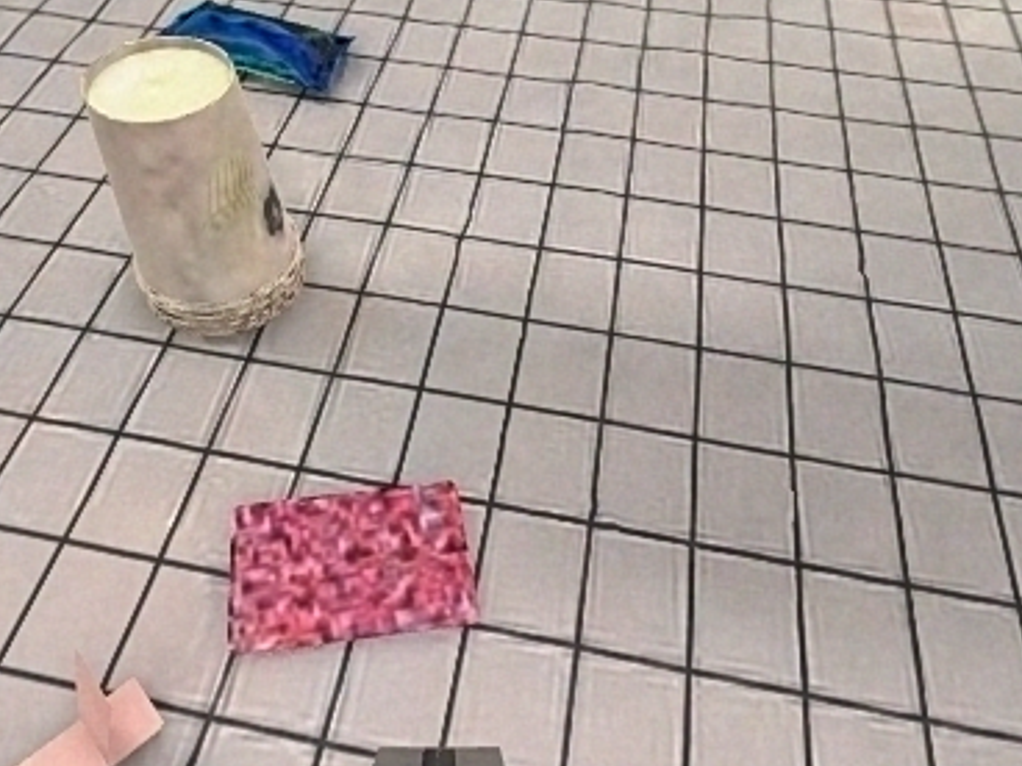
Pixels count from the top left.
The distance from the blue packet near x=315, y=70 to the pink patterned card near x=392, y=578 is 308 mm.
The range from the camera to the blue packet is 411 mm.
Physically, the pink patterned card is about 85 mm in length.
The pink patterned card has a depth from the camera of 256 mm.
